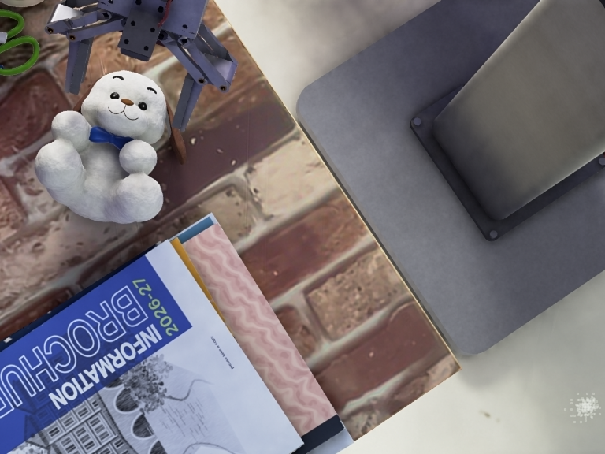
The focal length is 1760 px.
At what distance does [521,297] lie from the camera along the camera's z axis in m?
2.33

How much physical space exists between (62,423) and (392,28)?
107.9 centimetres

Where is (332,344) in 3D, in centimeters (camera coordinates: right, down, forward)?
(2.7, 10.4, 155.8)

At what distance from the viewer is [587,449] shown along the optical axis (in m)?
2.35

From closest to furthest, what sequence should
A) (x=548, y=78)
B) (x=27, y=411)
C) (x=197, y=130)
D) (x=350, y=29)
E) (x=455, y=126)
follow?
1. (x=27, y=411)
2. (x=197, y=130)
3. (x=548, y=78)
4. (x=455, y=126)
5. (x=350, y=29)

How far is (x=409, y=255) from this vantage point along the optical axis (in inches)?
91.22

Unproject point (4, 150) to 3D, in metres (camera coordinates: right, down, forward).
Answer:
(-0.263, -0.067, 1.551)

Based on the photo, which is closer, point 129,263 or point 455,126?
point 129,263

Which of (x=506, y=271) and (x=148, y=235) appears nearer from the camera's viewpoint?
(x=148, y=235)

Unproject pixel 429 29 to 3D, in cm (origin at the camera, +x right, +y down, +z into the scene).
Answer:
(17.0, -26.4, 236.5)

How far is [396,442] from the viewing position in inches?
91.47

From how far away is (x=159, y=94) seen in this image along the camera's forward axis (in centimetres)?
153.2

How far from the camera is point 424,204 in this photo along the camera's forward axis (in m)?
2.33

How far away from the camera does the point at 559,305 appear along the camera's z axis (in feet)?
7.79

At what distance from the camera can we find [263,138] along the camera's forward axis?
1578 mm

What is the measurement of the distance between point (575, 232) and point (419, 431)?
0.33 metres

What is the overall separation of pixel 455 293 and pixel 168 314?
2.892ft

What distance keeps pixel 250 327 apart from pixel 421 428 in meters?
0.85

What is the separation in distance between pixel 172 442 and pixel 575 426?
99.7 centimetres

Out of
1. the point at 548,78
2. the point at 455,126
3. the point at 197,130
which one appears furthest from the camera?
the point at 455,126

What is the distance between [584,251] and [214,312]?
960 millimetres

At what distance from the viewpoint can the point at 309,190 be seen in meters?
1.58

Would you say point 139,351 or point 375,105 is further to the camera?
point 375,105
